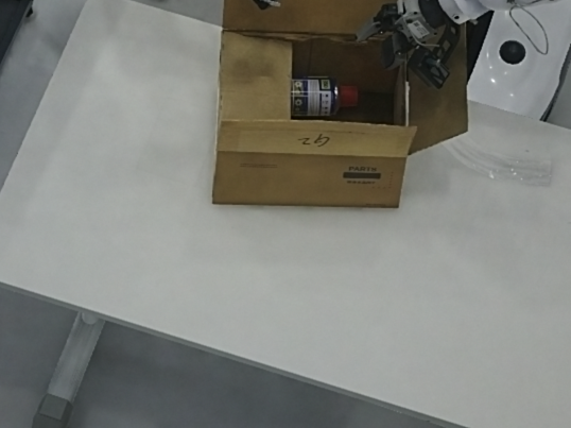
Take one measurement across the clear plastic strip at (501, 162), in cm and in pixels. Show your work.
Physical size ≈ 19.3 cm
Edge pixels: (442, 144), (549, 178)
Size in the image = √((549 − 442)² + (178 − 144)²) = 112 px
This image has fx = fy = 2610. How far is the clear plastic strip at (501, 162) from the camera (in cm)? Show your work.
Distance from the camera = focal length × physical size ÷ size in the image = 2610 × 19.3 ÷ 112 = 449.8 cm
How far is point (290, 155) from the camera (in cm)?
416.7
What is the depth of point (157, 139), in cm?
435.7
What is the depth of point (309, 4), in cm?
427.6
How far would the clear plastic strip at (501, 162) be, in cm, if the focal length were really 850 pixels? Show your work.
Distance from the camera = focal length × physical size ÷ size in the image = 850 × 19.3 ÷ 112 = 146.5 cm
